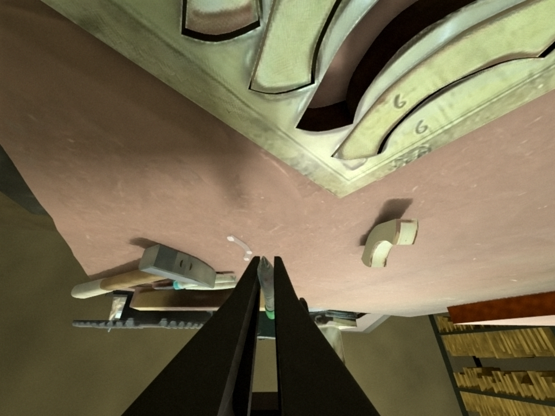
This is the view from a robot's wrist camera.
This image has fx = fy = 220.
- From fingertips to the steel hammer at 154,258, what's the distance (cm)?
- 19.9 centimetres
